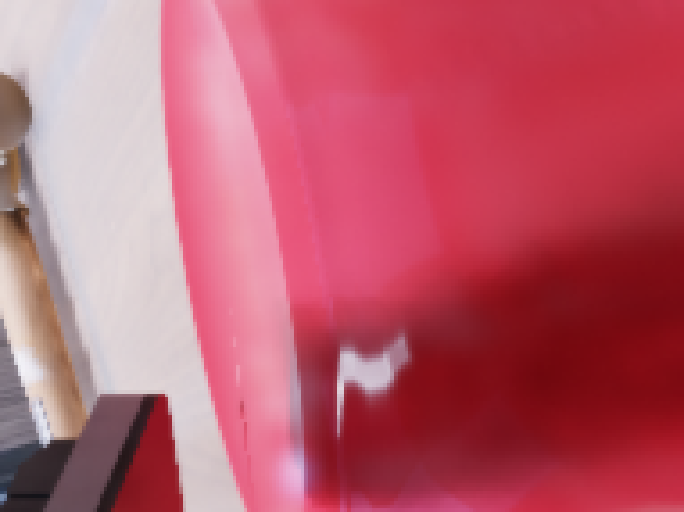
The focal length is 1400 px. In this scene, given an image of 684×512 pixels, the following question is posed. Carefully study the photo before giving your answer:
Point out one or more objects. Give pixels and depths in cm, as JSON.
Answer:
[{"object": "red bowl", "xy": [564, 284], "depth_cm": 13.8}]

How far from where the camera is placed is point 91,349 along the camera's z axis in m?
0.672

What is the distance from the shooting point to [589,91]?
0.450 feet

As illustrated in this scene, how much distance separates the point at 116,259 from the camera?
22.68 inches

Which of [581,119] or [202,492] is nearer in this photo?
[581,119]

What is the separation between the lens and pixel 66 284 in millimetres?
690

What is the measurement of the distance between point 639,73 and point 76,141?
1.556 ft

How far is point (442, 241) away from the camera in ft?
0.464

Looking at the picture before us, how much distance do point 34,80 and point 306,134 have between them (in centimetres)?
51.1

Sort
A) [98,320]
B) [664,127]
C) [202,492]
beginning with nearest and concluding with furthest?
[664,127] < [202,492] < [98,320]

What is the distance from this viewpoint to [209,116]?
188mm

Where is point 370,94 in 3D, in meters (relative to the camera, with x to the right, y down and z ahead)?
(0.003, -0.016, 0.145)

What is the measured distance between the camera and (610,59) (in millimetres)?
137

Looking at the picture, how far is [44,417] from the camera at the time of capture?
68.1 centimetres

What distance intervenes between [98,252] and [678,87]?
0.488m

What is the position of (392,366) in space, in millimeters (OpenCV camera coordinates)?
(5, 12, 146)

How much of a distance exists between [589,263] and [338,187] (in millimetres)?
28

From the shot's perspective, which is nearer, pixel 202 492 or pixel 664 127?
pixel 664 127
